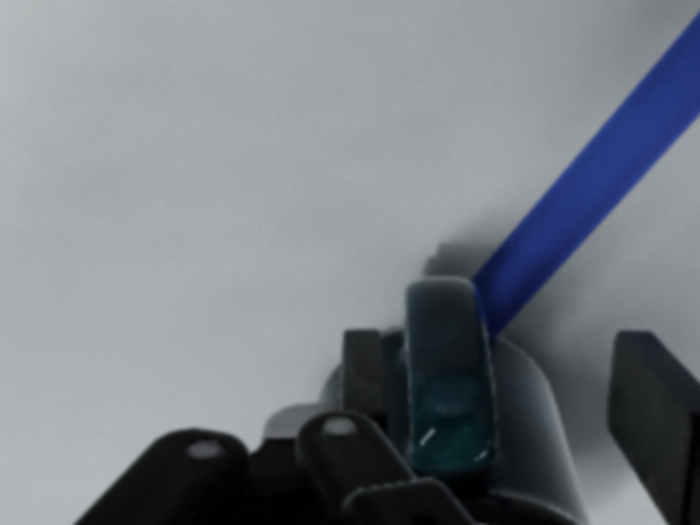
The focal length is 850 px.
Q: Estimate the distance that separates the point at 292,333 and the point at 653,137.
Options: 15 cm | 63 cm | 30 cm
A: 15 cm
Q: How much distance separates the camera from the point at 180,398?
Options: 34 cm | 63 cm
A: 34 cm
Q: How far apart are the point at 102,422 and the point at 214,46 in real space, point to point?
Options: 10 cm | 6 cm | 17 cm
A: 17 cm
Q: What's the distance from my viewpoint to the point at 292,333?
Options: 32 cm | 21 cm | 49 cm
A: 32 cm
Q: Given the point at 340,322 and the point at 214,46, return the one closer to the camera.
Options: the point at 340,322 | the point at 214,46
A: the point at 214,46
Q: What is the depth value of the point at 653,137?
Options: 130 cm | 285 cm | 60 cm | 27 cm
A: 27 cm
